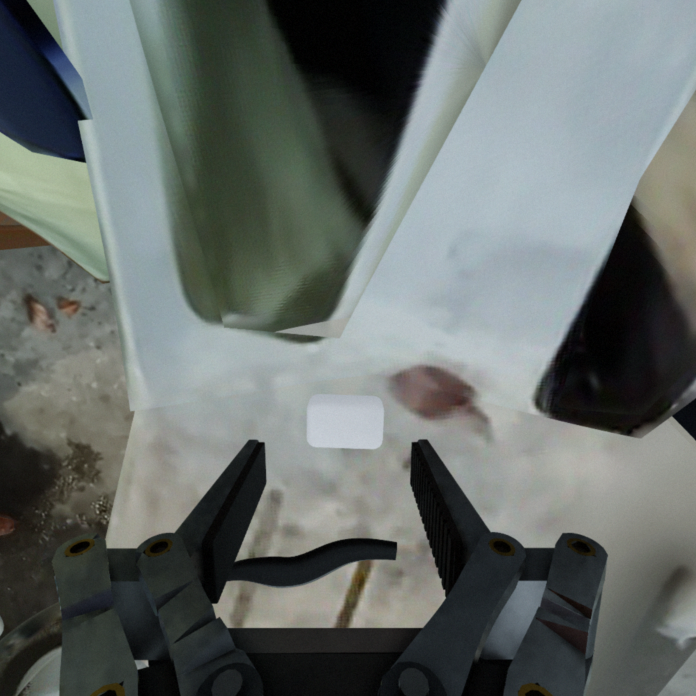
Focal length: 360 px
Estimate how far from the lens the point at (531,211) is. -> 133 mm.
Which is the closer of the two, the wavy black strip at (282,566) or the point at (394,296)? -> The point at (394,296).
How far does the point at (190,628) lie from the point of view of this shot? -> 67 mm.
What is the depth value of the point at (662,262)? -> 167 mm.
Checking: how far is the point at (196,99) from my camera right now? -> 149 mm.
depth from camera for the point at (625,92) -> 106 mm.
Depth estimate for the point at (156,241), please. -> 161 mm.
